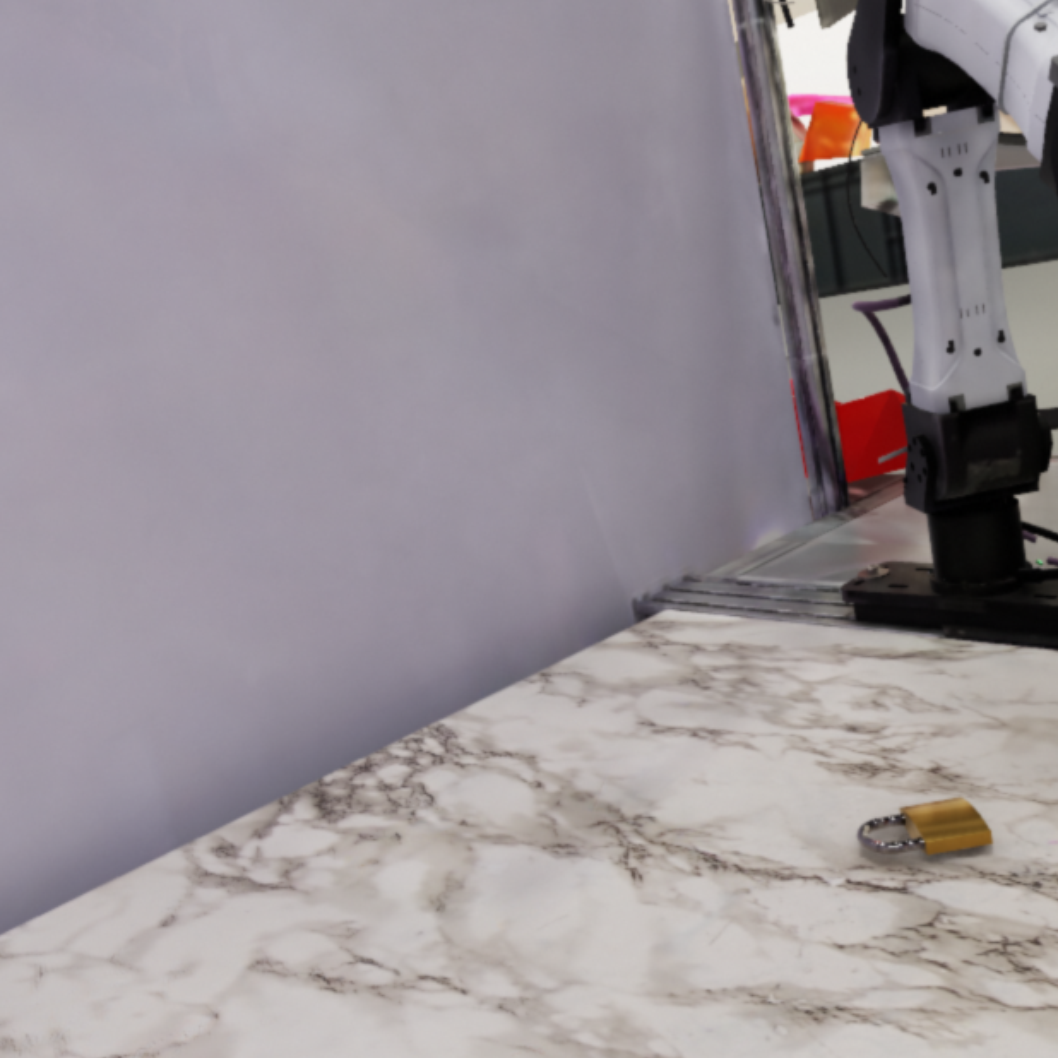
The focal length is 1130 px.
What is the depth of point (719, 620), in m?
0.952
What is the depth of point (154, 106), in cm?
76.3
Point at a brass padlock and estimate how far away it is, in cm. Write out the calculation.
Location: (942, 822)
Opposite edges: (857, 841), (982, 819)
Span in the image = sqrt((982 - 857)^2 + (841 - 819)^2) = 127 px
True span ≈ 5.9 cm
Depth = focal length * true span / span in the image = 1130 * 5.9 / 127 = 52.5 cm
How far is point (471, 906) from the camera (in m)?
0.580
